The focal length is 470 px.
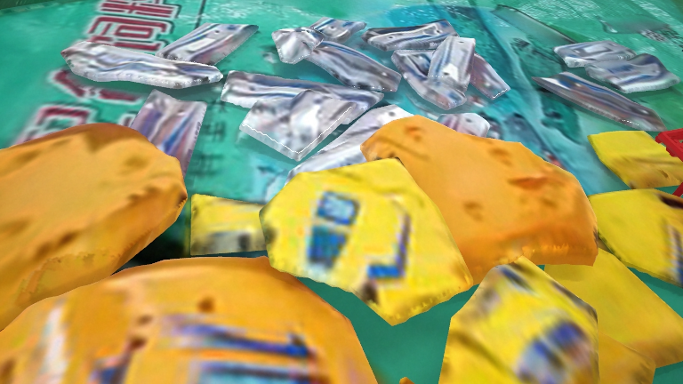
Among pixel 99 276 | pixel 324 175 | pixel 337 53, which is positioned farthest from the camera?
pixel 337 53

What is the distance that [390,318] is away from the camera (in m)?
0.10

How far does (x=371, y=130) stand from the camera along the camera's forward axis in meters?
0.18

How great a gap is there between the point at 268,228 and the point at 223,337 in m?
0.03

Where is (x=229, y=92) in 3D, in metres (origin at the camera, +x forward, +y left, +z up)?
(0.189, 0.045, 0.040)

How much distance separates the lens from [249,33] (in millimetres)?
229

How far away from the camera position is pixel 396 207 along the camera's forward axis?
0.423 ft

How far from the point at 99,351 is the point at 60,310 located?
0.01 meters

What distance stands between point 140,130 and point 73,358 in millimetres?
96

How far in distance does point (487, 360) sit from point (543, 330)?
19 mm

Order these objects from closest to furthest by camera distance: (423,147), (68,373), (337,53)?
(68,373)
(423,147)
(337,53)

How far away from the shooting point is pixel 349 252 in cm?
11.3

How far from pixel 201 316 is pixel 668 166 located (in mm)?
192

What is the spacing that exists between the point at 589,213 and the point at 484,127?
0.07 metres

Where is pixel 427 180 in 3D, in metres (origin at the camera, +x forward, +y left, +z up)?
(0.146, -0.027, 0.004)

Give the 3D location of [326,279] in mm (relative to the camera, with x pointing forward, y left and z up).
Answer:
(107, 3, -20)

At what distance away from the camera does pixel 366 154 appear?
0.515 feet

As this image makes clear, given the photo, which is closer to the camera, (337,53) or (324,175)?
(324,175)

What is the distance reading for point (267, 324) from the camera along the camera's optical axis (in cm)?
9.9

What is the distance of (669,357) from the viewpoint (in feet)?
0.41

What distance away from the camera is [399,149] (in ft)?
0.51

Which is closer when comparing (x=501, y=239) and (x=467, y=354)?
(x=467, y=354)

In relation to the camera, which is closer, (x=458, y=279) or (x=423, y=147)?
(x=458, y=279)
